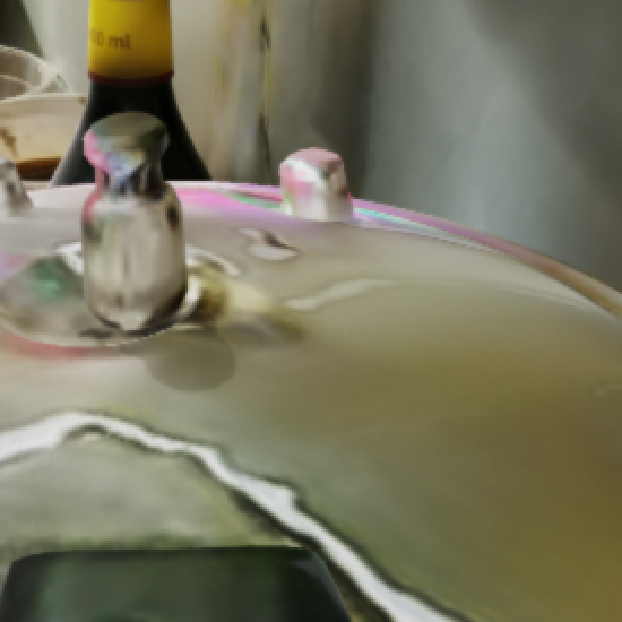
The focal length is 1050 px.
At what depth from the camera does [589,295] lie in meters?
0.287

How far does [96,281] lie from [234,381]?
37 millimetres

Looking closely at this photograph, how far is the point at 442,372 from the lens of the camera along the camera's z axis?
219 mm

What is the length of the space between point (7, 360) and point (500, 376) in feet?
0.328

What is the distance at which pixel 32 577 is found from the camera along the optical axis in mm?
148

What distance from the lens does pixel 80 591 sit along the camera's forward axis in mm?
146

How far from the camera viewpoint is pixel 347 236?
0.279m

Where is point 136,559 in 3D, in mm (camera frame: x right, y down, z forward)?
(-25, 36, 152)

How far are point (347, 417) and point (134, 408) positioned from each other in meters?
0.040

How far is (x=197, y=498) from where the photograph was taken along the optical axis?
0.586ft

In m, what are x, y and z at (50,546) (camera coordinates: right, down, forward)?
(-0.042, 0.038, 0.168)

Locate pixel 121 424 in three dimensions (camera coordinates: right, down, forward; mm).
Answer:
(-35, 21, 192)

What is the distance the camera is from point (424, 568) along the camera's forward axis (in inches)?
6.88

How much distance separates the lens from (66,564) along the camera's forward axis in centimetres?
15.0

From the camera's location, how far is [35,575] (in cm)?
14.8
